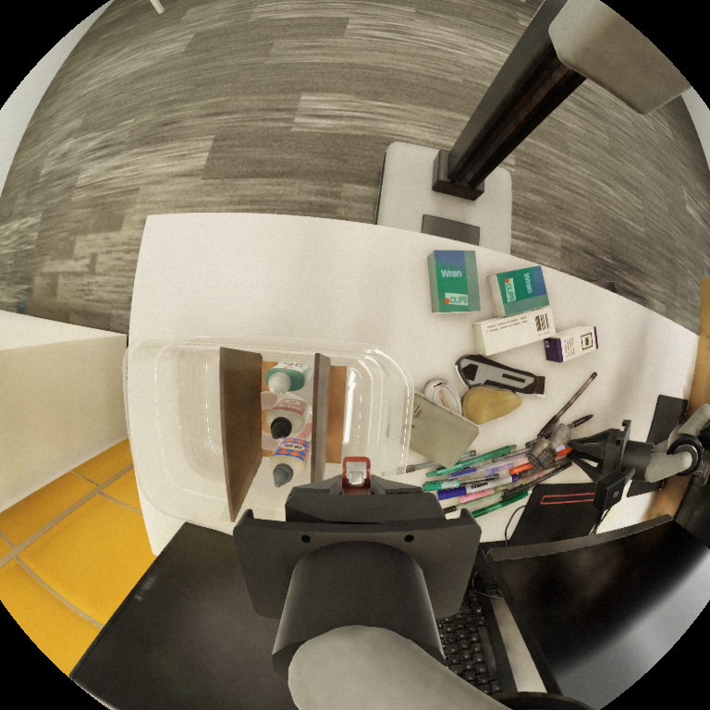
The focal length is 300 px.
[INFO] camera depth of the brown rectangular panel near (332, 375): 35.5 centimeters.
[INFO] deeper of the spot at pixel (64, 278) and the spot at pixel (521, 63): The spot at pixel (64, 278).
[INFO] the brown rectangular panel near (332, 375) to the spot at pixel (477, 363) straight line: 17.9 centimeters.
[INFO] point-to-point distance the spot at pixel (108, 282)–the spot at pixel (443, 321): 150.8 centimeters.
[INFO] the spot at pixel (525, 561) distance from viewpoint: 25.0 centimeters.
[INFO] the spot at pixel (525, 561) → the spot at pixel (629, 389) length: 36.8 centimeters.
